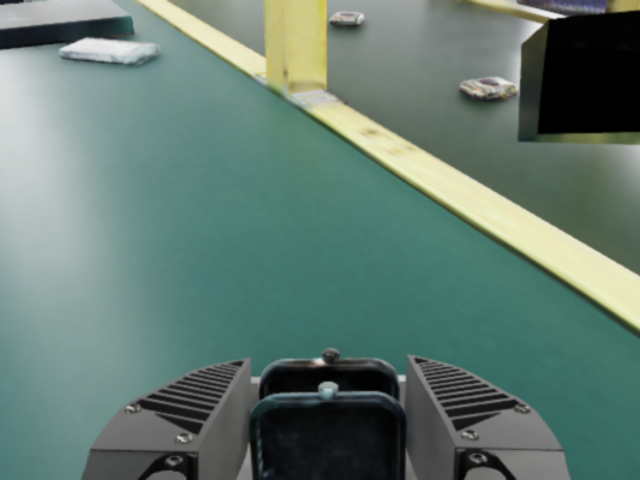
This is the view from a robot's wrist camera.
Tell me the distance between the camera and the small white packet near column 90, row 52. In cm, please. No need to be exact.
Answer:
65cm
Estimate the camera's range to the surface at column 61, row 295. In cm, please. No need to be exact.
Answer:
31cm
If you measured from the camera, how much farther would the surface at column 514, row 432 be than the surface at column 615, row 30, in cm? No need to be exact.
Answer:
12cm
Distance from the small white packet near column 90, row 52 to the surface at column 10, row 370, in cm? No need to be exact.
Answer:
46cm
